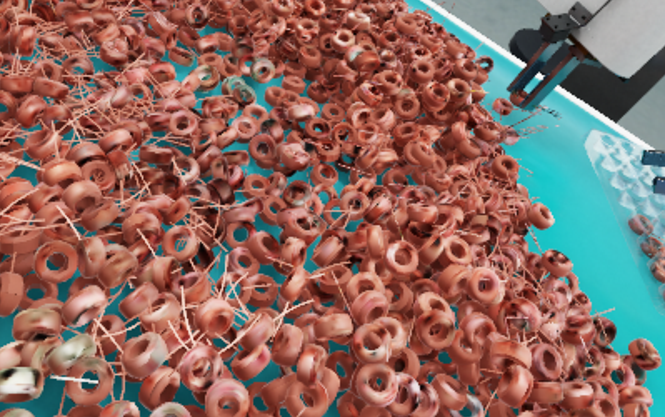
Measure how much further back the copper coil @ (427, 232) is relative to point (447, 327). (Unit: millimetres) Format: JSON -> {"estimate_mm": 69}
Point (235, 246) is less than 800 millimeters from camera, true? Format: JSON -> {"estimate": true}
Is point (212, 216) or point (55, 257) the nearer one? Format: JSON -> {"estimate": "point (55, 257)"}
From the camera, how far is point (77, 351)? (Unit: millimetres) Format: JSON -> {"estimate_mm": 306}
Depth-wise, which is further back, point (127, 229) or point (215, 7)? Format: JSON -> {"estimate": "point (215, 7)"}
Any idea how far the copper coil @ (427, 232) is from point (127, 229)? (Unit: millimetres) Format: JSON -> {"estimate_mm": 239}
